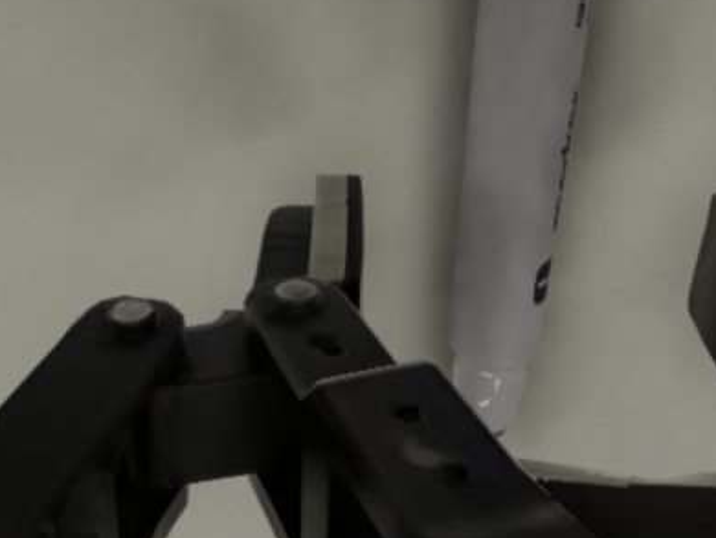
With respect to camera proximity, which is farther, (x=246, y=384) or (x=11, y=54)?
(x=11, y=54)

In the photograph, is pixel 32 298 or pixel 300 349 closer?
pixel 300 349

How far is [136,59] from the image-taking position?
176mm

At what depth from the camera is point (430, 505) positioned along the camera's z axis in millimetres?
81

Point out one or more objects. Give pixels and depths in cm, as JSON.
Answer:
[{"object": "white marker", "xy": [522, 206], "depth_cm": 17.0}]

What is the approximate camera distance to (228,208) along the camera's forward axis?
0.189m

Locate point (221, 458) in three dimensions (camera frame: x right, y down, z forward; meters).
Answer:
(-0.016, 0.022, 0.119)

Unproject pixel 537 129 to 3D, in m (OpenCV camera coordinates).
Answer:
(0.028, -0.022, 0.164)

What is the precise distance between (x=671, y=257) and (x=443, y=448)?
0.118 meters

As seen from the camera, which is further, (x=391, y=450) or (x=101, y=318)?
(x=101, y=318)

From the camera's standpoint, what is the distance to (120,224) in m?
0.191

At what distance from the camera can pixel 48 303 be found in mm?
199

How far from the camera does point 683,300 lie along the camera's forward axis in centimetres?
19.8

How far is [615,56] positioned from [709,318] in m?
0.048

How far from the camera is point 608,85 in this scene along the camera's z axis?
0.586 ft

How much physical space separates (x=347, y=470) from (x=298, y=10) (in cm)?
10.2

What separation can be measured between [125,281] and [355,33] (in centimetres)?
6.5

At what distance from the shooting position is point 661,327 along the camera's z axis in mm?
201
